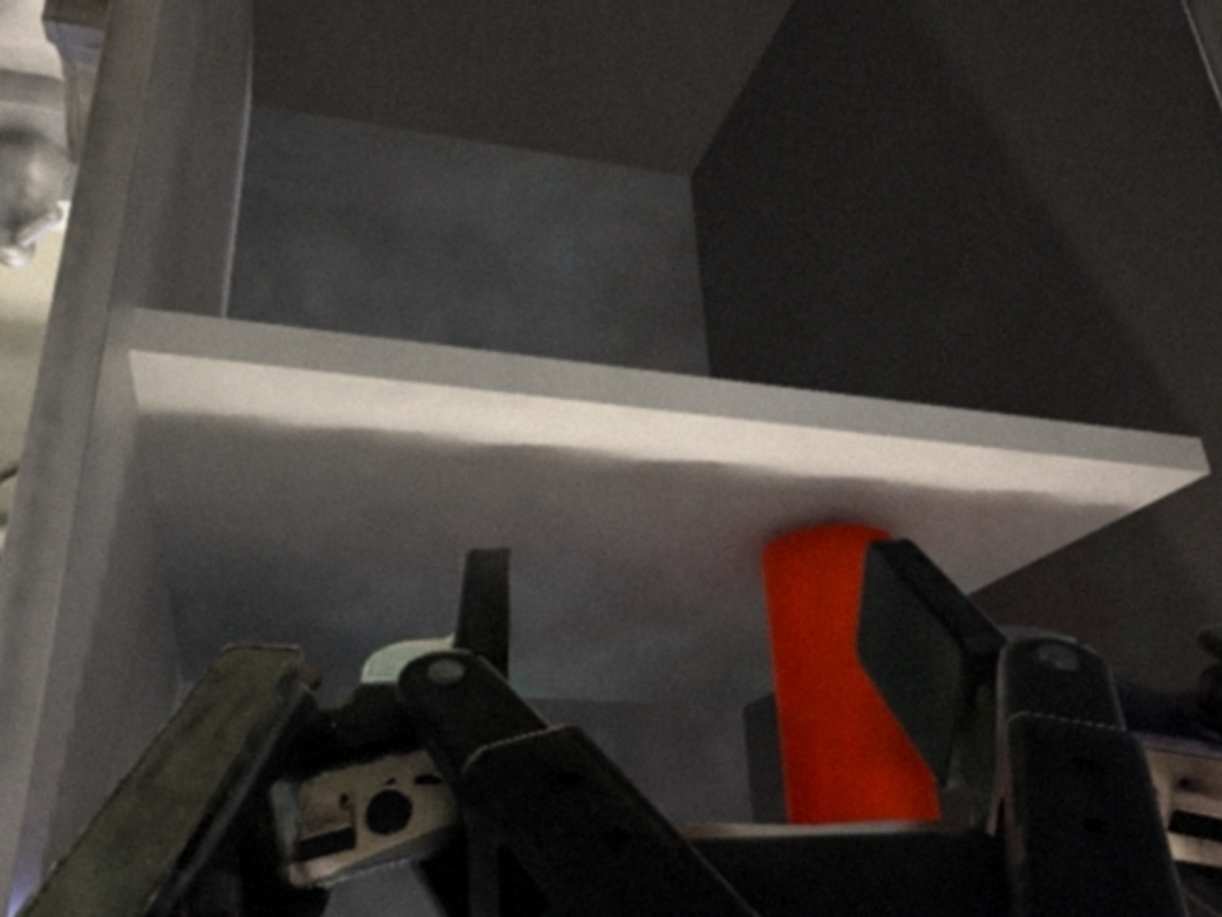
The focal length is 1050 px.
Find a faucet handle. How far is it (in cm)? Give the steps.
Pixel: (30, 204)
Opposite edges: (20, 265), (28, 134)
Span in the image = sqrt((28 - 20)^2 + (265 - 134)^2) = 131 px
Real span ≈ 5.3 cm
Depth = focal length * real span / span in the image = 1050 * 5.3 / 131 = 42.5 cm
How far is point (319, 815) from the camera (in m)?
0.115
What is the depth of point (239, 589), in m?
0.311
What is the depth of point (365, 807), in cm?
11.7
